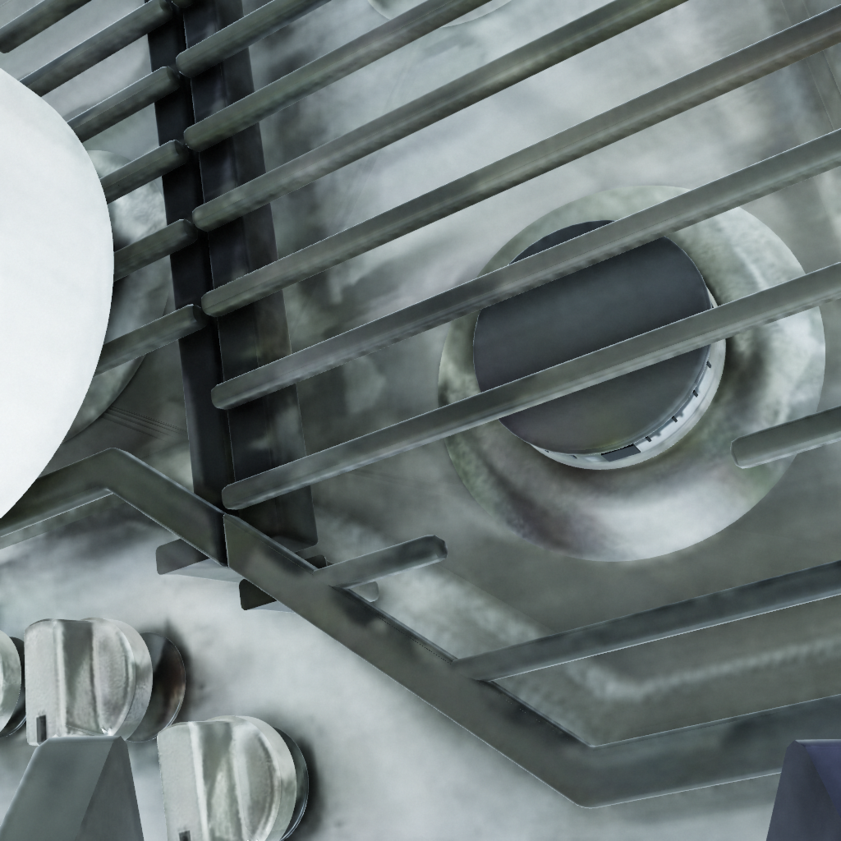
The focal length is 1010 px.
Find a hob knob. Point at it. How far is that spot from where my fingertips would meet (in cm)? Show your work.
Where the fingertips would meet: pixel (448, 774), depth ≈ 9.7 cm
Hob knob: pixel (116, 679), depth ≈ 33.2 cm
Forward = object depth - fingertip depth = 33.2 - 9.7 = 23.5 cm
Right of the fingertips ≈ -10.3 cm
Down from the fingertips ≈ 5.1 cm
Total distance = √(forward² + right² + down²) = √(23.5² + (-10.3)² + 5.1²) = 26.2 cm
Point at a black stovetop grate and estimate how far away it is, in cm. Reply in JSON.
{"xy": [264, 536], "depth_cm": 30.7}
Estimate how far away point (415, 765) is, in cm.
30.9
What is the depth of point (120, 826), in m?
0.09
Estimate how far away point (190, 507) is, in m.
0.32
